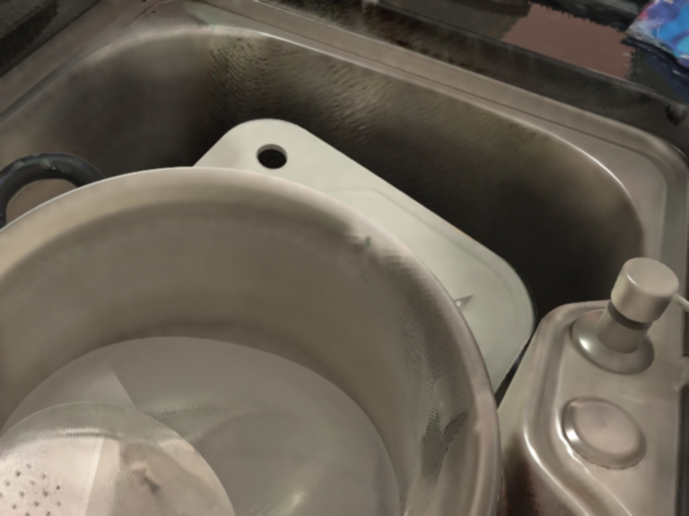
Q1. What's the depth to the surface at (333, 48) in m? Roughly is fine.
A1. 0.65 m

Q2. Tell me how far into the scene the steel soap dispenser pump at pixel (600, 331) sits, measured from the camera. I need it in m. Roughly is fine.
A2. 0.46 m

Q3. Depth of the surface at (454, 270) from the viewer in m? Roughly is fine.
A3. 0.61 m

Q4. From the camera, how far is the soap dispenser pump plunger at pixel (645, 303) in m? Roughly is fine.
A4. 0.44 m

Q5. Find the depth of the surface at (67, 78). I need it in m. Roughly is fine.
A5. 0.57 m

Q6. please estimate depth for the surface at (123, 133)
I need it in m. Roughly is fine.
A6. 0.66 m

